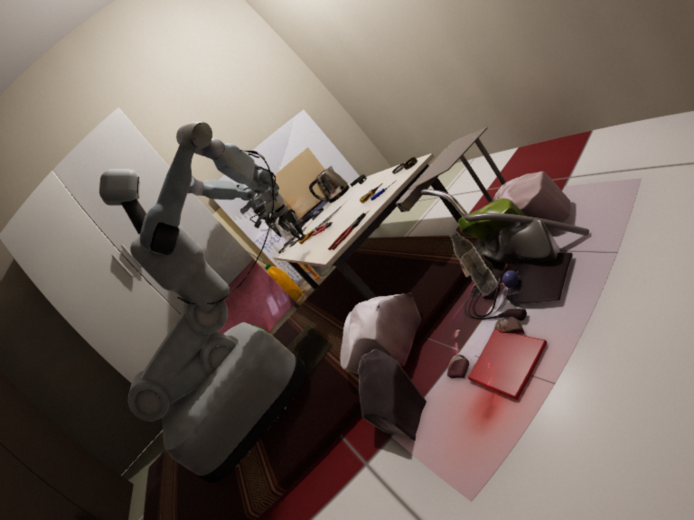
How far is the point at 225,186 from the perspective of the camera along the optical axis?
165.2 cm

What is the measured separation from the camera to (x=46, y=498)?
93.9 centimetres

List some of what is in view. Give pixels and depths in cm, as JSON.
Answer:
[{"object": "red slab", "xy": [515, 368], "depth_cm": 72.2}, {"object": "steel electric kettle", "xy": [333, 181], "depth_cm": 192.1}]

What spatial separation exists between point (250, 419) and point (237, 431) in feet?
0.209

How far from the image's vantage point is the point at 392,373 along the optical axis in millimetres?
850

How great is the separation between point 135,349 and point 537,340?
1.839 meters

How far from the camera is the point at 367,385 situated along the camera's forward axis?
0.884m

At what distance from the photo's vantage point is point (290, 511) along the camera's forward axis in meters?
0.821

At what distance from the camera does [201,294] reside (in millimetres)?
1170

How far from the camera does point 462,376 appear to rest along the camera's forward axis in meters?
0.831

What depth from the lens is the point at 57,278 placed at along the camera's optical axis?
1430 millimetres

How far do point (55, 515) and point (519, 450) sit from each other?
1.877 meters

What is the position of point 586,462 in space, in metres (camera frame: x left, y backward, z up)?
(-0.424, -0.450, -0.359)

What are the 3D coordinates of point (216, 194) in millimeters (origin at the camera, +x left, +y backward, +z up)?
(641, -1635, 322)

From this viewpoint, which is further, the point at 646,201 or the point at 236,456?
the point at 236,456

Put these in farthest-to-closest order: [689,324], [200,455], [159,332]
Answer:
[159,332], [200,455], [689,324]

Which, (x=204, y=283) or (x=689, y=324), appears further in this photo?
(x=204, y=283)

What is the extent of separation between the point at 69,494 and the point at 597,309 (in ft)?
7.493
